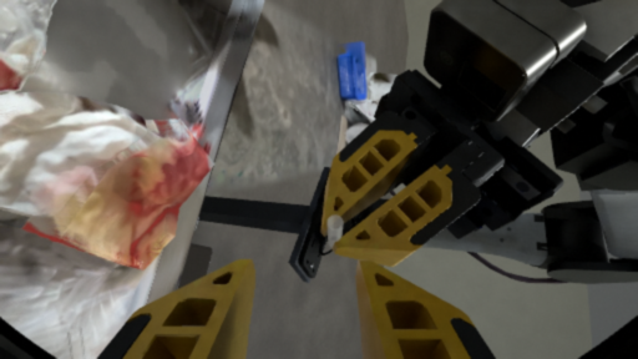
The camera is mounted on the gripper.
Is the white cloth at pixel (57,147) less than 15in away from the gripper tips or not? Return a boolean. True
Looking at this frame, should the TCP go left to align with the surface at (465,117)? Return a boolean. False
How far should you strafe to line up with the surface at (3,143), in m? left: 0.150
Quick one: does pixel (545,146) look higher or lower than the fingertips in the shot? Higher
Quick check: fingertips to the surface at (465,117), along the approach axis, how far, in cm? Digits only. 7.6
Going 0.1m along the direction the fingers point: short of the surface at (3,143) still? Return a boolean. False
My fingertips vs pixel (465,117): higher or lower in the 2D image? Lower
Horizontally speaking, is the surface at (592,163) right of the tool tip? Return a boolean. True
